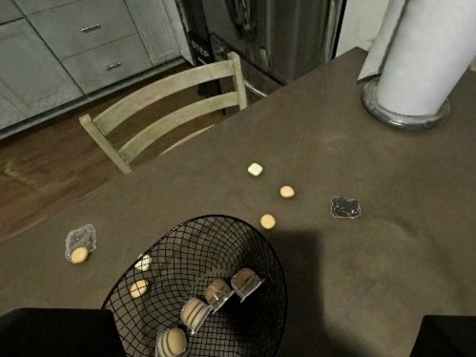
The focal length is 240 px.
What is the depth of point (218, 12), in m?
1.139
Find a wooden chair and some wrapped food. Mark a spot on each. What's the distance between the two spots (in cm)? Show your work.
Wooden chair: at (112, 115), depth ~ 59.1 cm
Wrapped food: at (245, 276), depth ~ 32.3 cm
Gap in the image plane ~ 43.8 cm
Depth gap = 59.1 - 32.3 = 26.8 cm
Straight-line distance = sqrt(gap in the image plane**2 + depth gap**2) = sqrt(43.8**2 + 26.8**2) = 51.3 cm
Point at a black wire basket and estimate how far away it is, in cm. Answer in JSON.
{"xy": [233, 218], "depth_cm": 28.9}
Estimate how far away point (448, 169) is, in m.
0.442
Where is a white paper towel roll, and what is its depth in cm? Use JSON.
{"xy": [444, 24], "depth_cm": 36.3}
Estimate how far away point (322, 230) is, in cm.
38.8
